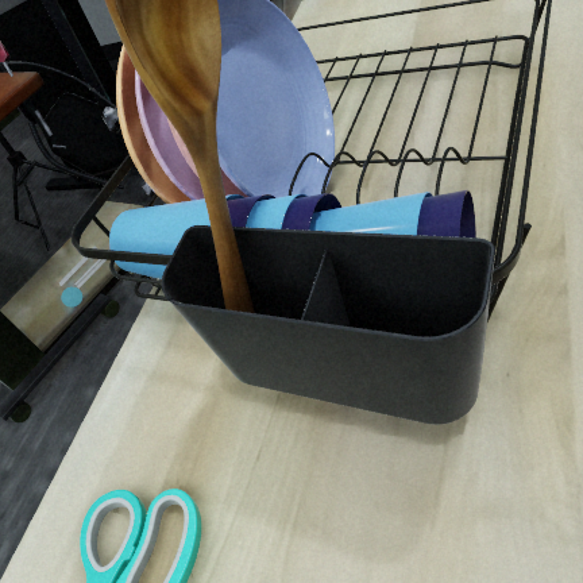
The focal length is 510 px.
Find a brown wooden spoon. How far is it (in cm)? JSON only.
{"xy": [176, 49], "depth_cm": 21.9}
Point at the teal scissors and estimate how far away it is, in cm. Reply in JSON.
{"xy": [132, 562], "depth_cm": 29.8}
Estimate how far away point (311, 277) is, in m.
0.28
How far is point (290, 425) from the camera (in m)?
0.33
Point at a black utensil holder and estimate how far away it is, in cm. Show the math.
Pixel: (332, 348)
Edges: (183, 317), (485, 332)
Apparent size = sqrt((485 - 183)^2 + (332 - 317)^2) = 302 px
Actual size: about 13.6 cm
Distance from the camera = focal length * actual size / apparent size = 510 * 13.6 / 302 = 23.0 cm
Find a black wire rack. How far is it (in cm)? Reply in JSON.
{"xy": [506, 267], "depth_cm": 24.1}
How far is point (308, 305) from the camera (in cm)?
23.9
